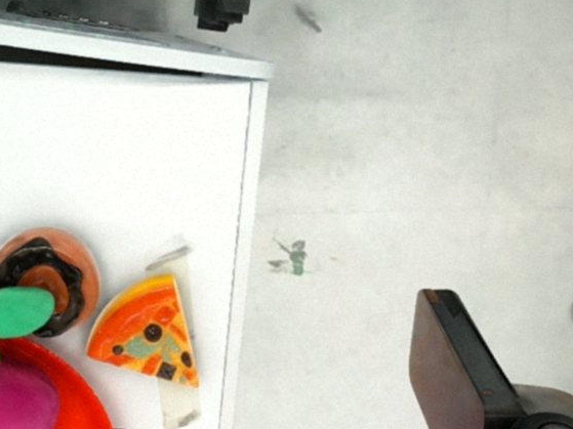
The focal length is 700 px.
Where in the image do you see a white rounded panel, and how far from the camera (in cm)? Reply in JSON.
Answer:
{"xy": [141, 51], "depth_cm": 32.1}

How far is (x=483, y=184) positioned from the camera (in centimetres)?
135.5

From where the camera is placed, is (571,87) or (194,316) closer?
(194,316)

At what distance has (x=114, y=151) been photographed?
1.228 ft

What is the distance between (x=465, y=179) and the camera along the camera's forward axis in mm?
1344

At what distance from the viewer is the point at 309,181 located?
4.184 ft

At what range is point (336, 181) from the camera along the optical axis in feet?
4.22

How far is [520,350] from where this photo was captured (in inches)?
57.96

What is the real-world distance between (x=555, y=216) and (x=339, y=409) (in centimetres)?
55.6

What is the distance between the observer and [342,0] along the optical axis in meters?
1.20

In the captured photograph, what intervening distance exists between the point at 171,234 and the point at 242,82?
94 mm

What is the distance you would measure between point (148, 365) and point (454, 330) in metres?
0.30

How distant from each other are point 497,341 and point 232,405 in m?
1.13

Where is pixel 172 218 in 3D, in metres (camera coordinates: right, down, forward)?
(-0.064, 0.002, 0.392)

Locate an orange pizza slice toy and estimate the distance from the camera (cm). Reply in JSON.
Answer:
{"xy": [165, 350], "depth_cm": 39.5}

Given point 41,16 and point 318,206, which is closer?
point 41,16

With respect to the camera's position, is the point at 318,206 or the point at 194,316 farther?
the point at 318,206

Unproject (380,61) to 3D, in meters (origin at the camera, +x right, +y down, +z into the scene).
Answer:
(0.163, -0.268, 1.245)

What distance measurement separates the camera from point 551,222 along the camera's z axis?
4.623 ft
